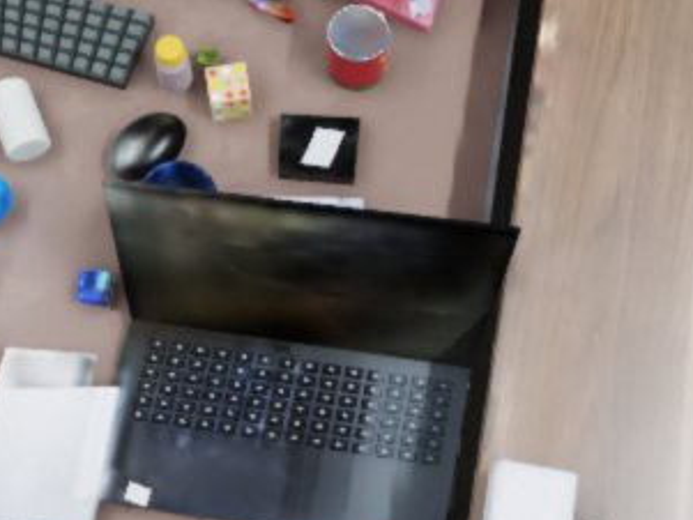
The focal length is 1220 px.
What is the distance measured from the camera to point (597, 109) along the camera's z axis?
124.5 centimetres

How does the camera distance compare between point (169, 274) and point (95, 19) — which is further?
point (95, 19)

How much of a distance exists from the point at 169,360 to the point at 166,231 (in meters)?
0.154

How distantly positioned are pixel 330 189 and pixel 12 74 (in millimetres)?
390

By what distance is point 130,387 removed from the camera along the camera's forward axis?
48.97 inches

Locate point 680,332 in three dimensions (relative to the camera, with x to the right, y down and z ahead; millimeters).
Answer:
(308, 65, 1175)

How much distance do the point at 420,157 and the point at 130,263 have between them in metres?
0.348

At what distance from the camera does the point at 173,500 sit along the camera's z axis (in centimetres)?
121.1

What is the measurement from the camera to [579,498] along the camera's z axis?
1.124 m

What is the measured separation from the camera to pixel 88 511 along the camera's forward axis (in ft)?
3.912

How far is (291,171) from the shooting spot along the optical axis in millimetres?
1316

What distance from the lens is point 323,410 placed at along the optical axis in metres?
1.241

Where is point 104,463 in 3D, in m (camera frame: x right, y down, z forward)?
(-0.238, 0.200, 1.213)

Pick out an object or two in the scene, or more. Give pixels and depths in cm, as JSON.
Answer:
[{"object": "laptop", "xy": [369, 316], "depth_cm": 122.2}, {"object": "keyboard", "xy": [102, 33], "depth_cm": 136.9}, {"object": "paper", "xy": [65, 373], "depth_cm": 125.8}]

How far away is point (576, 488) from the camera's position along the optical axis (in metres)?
1.126

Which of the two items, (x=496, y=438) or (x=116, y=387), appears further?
(x=116, y=387)

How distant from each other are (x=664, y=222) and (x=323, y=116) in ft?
1.227
